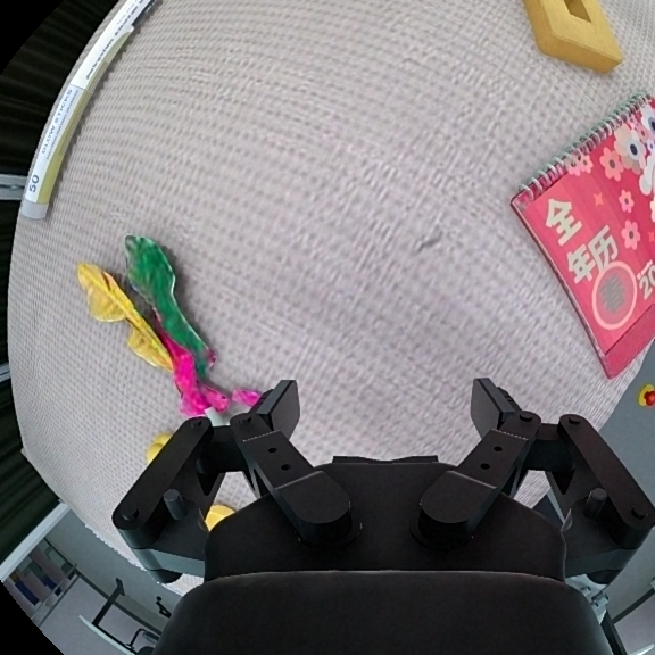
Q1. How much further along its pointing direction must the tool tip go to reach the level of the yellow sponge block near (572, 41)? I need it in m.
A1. 0.038 m

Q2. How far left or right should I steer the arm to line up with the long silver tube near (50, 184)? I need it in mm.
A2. 365 mm left

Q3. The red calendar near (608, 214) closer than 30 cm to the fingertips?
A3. yes

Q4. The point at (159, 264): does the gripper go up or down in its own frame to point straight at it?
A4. up

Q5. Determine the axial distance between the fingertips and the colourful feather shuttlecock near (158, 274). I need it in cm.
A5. 5.2 cm

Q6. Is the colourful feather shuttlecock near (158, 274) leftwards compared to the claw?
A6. yes

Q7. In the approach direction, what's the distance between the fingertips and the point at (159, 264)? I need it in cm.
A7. 5.2 cm

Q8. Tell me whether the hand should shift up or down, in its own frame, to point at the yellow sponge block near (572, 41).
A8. up

